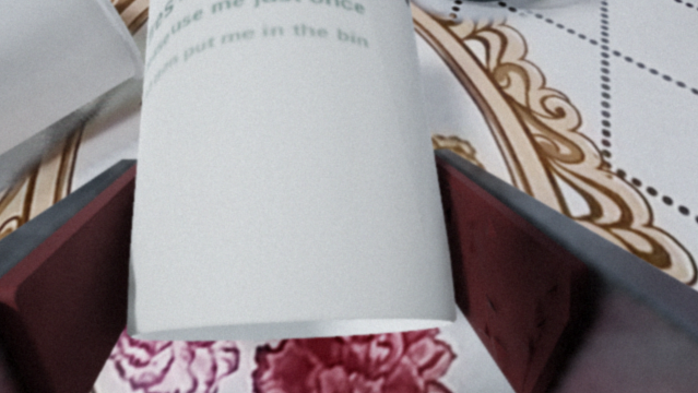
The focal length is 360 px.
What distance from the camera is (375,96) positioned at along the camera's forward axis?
50 millimetres

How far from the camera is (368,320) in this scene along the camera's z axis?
0.266 feet

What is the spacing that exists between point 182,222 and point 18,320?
0.064 feet

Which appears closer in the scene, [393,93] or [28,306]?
[28,306]

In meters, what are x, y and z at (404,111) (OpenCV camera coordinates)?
(0.007, -0.012, 0.054)

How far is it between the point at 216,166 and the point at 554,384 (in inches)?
1.93

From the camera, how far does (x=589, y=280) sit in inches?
1.68

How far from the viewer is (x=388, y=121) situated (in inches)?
1.96

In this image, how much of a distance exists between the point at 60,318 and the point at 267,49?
0.043m

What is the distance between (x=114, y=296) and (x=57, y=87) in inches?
2.97

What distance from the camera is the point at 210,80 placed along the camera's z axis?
4.5 cm

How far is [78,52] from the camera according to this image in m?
0.087

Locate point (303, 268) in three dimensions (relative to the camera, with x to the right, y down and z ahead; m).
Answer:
(-0.006, 0.008, 0.038)

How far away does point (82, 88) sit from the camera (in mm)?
96

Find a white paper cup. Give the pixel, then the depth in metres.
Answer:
(294,211), 0.040 metres

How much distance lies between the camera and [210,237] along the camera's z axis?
39 millimetres
